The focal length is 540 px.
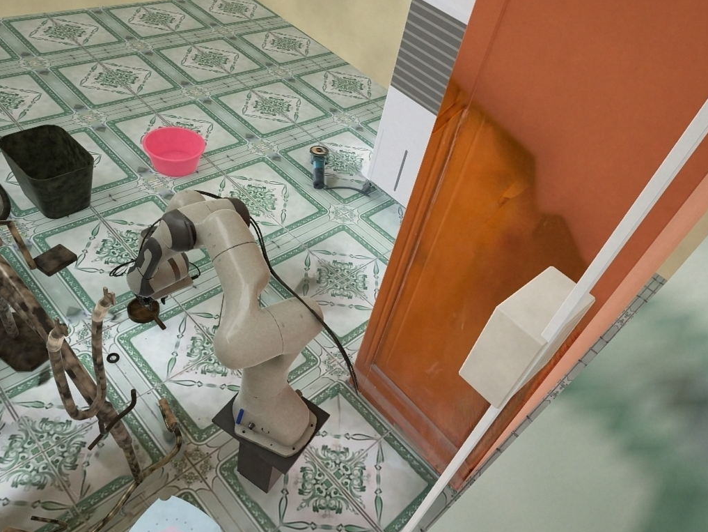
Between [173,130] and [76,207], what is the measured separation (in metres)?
0.615

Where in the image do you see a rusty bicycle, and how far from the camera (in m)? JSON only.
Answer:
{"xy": [23, 337], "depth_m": 1.732}

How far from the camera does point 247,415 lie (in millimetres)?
1342

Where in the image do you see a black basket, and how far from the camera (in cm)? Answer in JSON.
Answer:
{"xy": [38, 169], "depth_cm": 229.2}

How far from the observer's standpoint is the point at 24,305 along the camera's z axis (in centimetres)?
124.4

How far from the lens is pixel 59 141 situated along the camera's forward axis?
2277mm

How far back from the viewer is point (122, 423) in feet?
4.349

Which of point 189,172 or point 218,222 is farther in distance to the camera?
point 189,172

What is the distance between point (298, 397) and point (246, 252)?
42.4 centimetres

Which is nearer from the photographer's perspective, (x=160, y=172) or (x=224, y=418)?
(x=224, y=418)

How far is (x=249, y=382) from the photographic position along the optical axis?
1.265 meters

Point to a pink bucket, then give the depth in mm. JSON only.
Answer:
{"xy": [184, 156], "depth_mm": 2630}

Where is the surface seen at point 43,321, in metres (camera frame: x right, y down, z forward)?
(-0.714, 0.126, 1.249)

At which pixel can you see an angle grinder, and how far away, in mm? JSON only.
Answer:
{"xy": [317, 154], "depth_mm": 2765}

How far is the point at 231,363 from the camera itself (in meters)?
1.120

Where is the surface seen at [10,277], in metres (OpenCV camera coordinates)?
(-0.789, 0.026, 1.249)

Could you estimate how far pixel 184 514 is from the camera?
137.6cm

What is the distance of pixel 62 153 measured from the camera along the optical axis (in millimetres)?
2308

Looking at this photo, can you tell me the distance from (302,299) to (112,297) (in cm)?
39.4

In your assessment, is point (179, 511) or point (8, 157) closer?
point (179, 511)

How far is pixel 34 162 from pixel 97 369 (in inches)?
58.24
